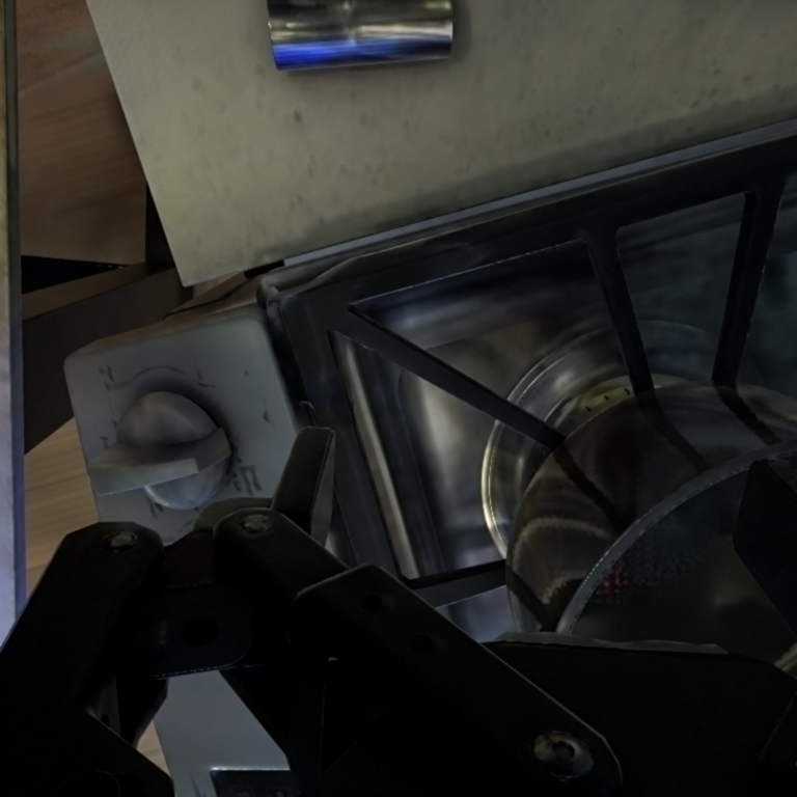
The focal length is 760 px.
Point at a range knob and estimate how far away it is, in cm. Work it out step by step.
Position in the image: (188, 438)
Edges: (116, 441), (227, 459)
Size in the image = sqrt((227 - 116)^2 + (459 - 441)^2) = 112 px
True size: about 5.0 cm
Depth = focal length * true size / size in the image = 760 * 5.0 / 112 = 33.9 cm
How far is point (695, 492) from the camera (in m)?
0.212
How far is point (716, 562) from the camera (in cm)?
32.9
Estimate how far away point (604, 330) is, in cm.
37.6
